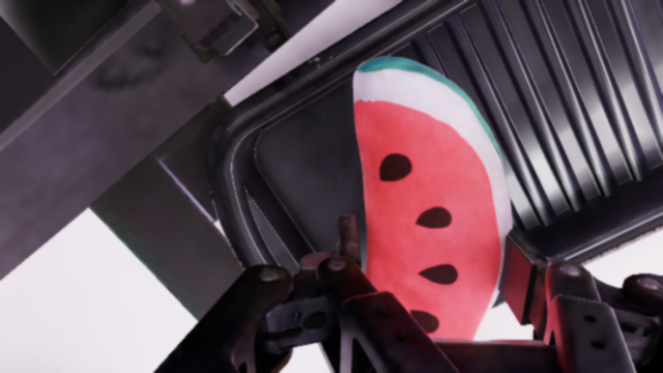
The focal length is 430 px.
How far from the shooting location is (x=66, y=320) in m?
0.26

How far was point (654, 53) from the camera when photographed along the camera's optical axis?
0.673ft

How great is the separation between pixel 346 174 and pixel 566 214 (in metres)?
0.12

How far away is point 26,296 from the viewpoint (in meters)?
0.26

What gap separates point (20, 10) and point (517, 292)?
21.2 centimetres

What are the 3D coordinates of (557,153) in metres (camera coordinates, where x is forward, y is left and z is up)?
(0.220, -0.116, 0.017)

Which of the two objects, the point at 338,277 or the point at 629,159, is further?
the point at 629,159

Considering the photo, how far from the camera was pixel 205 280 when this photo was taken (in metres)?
0.25

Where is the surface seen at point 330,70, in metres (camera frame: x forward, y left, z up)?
(0.181, 0.000, 0.049)

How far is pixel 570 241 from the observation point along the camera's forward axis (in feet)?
0.69

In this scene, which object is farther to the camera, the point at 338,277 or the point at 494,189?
the point at 494,189

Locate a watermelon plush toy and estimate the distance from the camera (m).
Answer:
(437, 174), 0.137 m

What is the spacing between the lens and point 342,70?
0.18m

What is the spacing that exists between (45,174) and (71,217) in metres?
0.12

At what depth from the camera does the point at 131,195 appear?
0.24m

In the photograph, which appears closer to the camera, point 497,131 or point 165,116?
point 497,131

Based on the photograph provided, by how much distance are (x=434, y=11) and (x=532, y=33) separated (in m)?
0.06

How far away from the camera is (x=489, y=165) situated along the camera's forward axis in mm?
140
